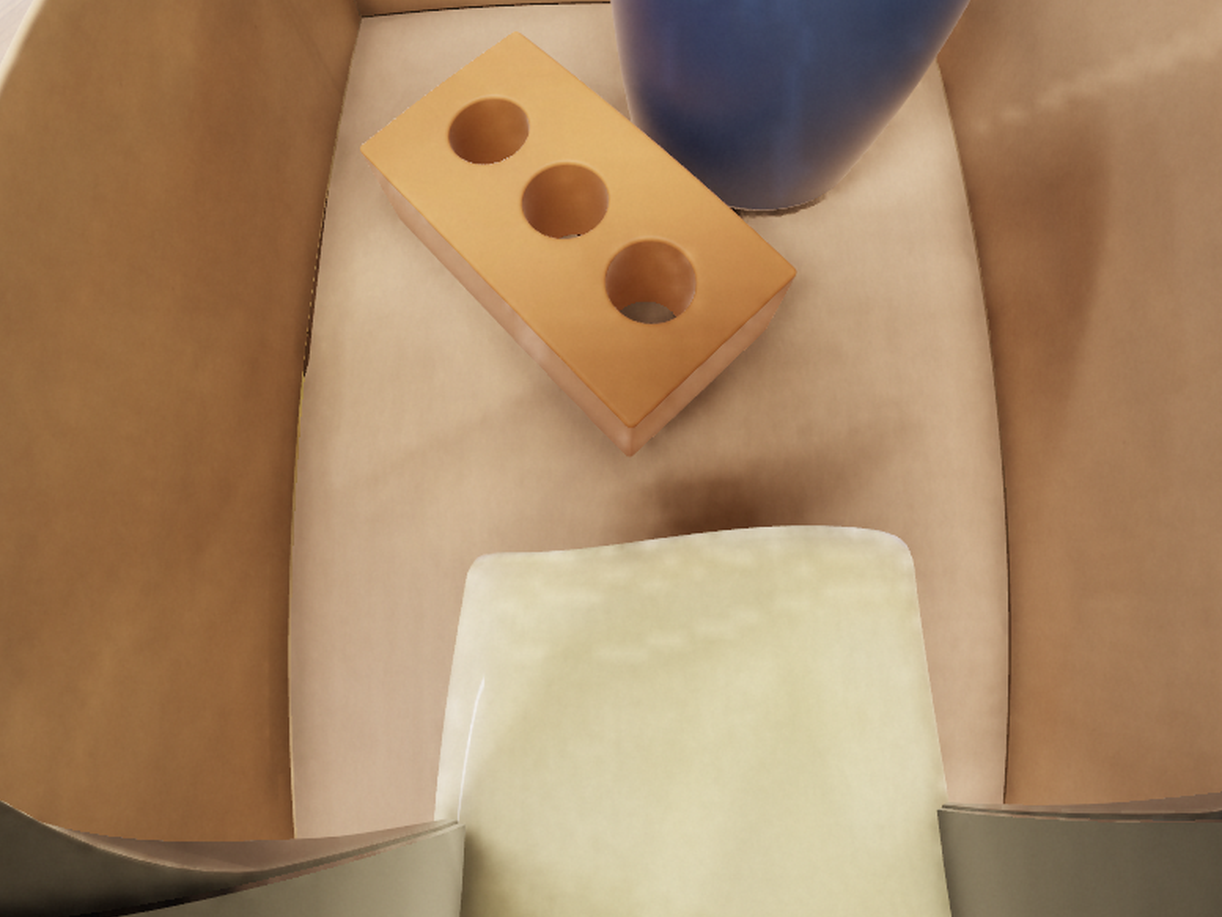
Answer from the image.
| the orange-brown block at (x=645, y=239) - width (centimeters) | 5.9 |
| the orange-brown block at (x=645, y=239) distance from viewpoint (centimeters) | 16.5 |
